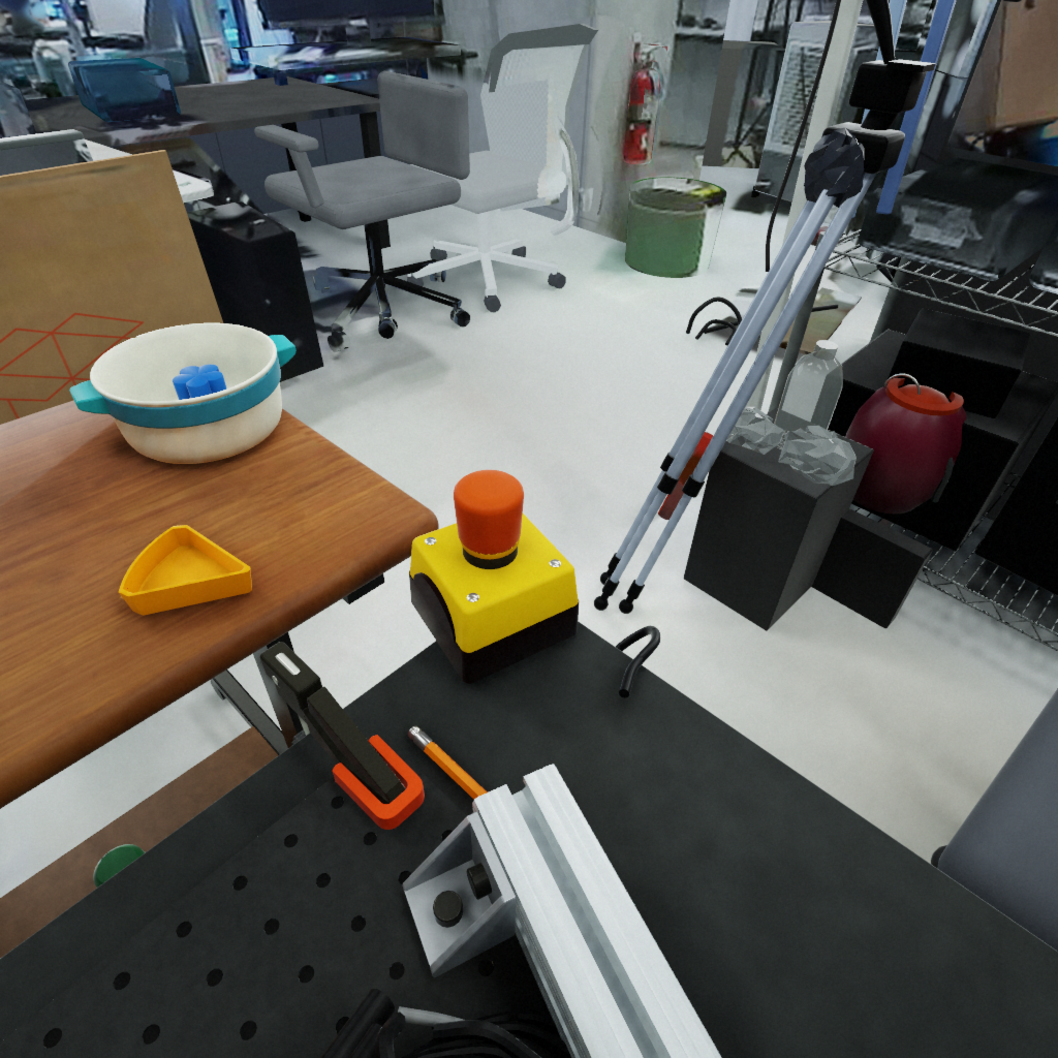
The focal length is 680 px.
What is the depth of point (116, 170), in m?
0.540
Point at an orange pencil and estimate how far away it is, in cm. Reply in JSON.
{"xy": [437, 754], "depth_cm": 35.3}
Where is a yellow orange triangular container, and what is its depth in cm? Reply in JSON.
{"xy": [177, 577], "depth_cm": 42.7}
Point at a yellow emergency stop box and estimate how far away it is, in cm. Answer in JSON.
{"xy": [511, 592], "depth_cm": 37.5}
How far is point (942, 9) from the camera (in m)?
0.997
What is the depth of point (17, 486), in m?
0.499
